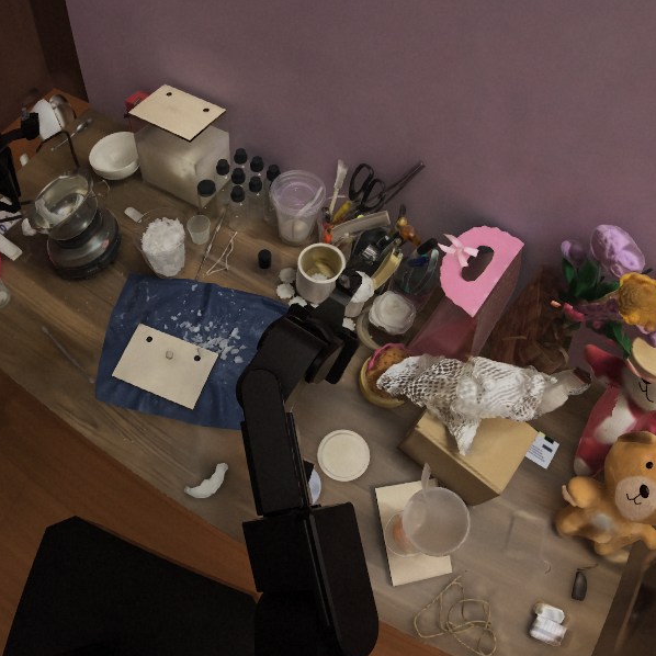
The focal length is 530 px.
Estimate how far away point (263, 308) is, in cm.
85.2
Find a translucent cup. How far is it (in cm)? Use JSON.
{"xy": [441, 517], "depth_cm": 65.6}
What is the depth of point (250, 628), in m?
1.098
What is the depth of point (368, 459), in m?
0.800
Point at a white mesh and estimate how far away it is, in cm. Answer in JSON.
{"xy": [538, 395], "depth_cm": 68.4}
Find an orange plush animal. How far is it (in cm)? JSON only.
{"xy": [637, 461], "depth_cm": 72.0}
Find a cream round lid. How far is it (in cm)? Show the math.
Position in the image: (352, 451)
Opposite edges: (317, 455), (369, 455)
Apparent size = 369 − 317 = 52 px
Real size ≈ 8.0 cm
Distance = focal length × real size ÷ apparent size = 530 × 8.0 ÷ 52 = 81.5 cm
